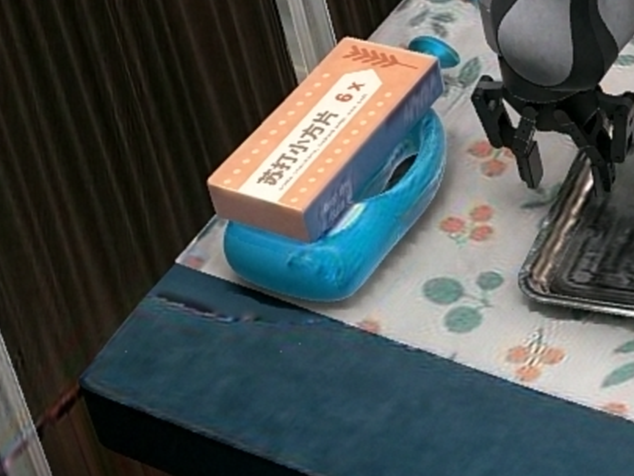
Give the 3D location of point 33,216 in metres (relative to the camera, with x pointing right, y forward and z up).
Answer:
(-0.248, 2.771, 0.019)

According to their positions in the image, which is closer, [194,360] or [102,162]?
[194,360]

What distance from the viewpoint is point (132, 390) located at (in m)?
2.569

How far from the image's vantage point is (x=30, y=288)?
2.797 m

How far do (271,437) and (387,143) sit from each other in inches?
11.10

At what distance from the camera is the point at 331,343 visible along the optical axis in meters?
2.563

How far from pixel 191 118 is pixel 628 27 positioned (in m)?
0.716

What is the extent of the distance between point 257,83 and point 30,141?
356 mm

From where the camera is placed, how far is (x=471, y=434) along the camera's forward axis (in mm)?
2457

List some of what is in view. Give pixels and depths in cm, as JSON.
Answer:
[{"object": "orange food box", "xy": [365, 100], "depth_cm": 262.4}, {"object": "blue pump bottle", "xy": [376, 237], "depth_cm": 258.3}]

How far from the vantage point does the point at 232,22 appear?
297.5cm

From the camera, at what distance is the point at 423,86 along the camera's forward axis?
103.98 inches

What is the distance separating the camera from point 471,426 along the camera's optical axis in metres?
2.463

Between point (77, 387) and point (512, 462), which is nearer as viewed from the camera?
point (512, 462)

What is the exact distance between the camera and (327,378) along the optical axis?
8.316 feet

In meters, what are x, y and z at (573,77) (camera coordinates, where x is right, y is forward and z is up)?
(0.189, 2.316, 0.118)

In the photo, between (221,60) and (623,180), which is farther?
(221,60)

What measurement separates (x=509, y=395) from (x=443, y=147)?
0.270m
